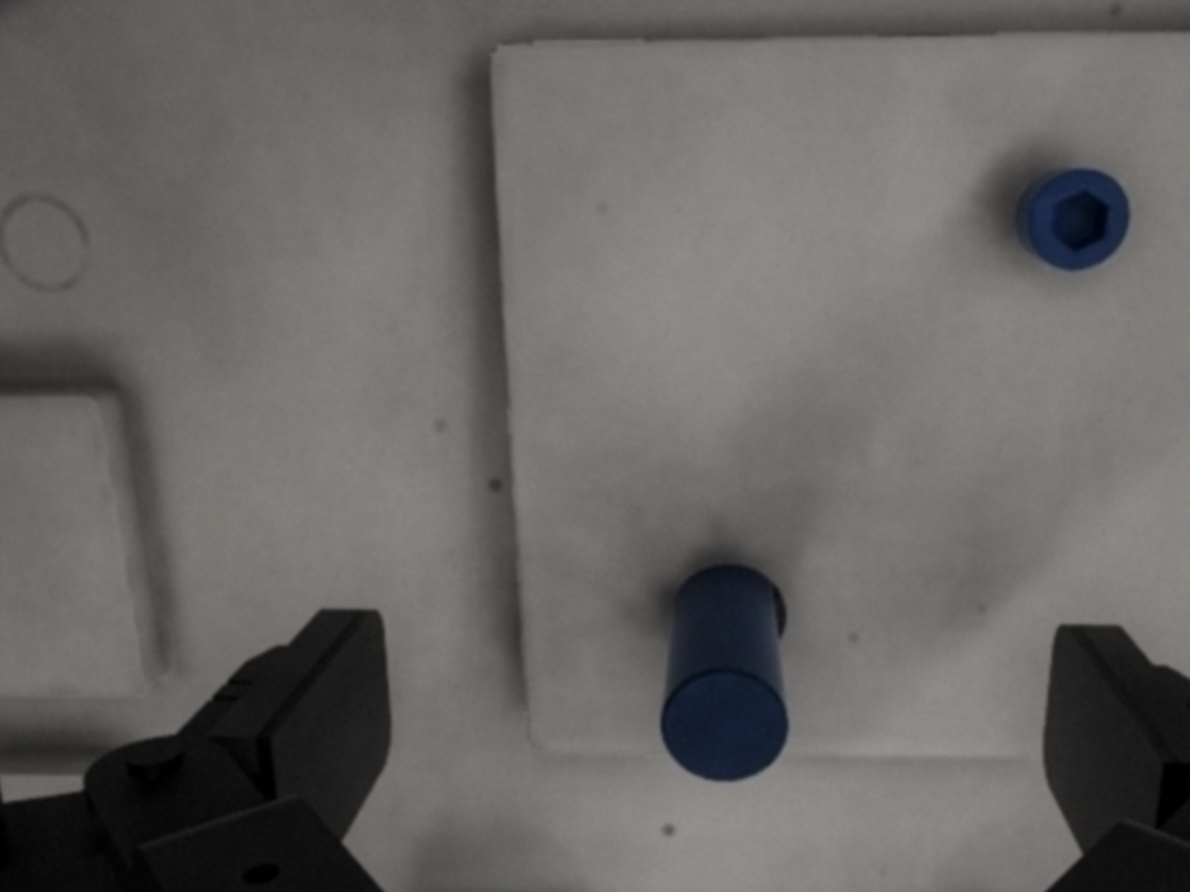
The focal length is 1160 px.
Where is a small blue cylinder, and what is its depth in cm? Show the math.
Location: (1050, 224)
Edge pixels: (1015, 206), (1127, 229)
Apparent span = √((1127 − 1015)² + (229 − 206)²) = 114 px
Physical span ≈ 1.4 cm
Distance from the camera = focal length × physical span / apparent span = 1160 × 1.4 / 114 = 14.2 cm
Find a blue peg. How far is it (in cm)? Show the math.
Location: (732, 701)
Edge pixels: (665, 673), (782, 673)
Apparent span = 782 − 665 = 117 px
Physical span ≈ 1.5 cm
Distance from the camera = focal length × physical span / apparent span = 1160 × 1.5 / 117 = 14.9 cm
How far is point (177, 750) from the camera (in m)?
0.106
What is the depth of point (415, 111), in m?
0.169
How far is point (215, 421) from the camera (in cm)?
18.5
